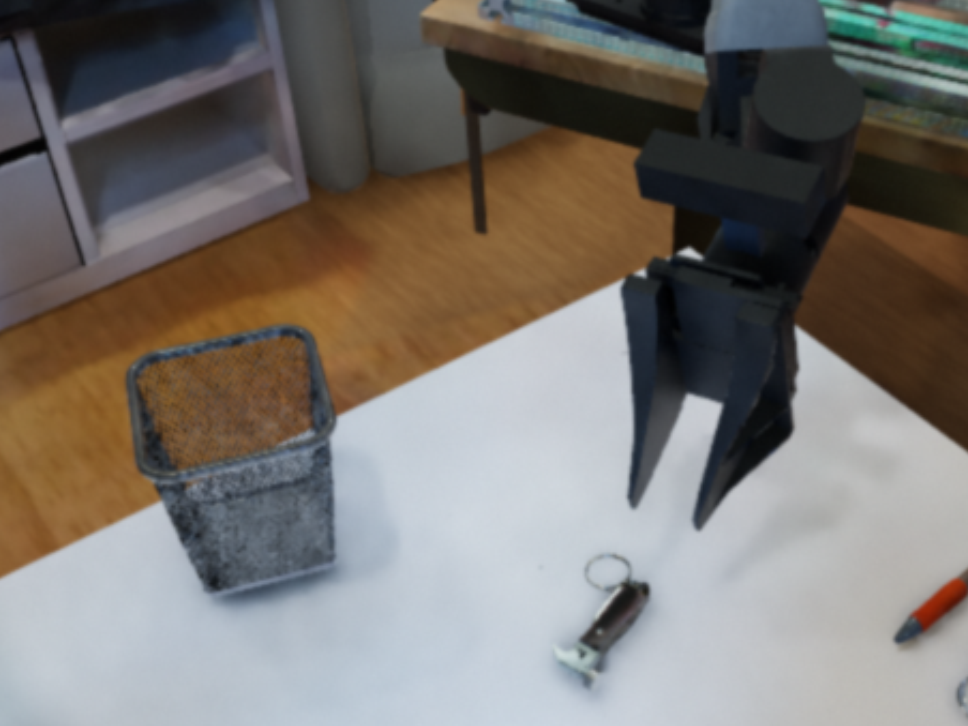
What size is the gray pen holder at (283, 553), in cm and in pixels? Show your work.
Real span ≈ 13.7 cm
Edges: (216, 338), (262, 584)
Span in pixels = √((262 − 216)² + (584 − 338)²) = 250 px
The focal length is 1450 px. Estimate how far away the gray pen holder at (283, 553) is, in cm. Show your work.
Distance from the camera = focal length × real span ÷ span in pixels = 1450 × 13.7 ÷ 250 = 79.5 cm
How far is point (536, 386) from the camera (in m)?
0.91
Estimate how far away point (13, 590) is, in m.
0.79
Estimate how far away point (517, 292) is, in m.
2.16
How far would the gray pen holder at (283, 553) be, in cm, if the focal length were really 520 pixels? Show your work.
Distance from the camera = focal length × real span ÷ span in pixels = 520 × 13.7 ÷ 250 = 28.5 cm
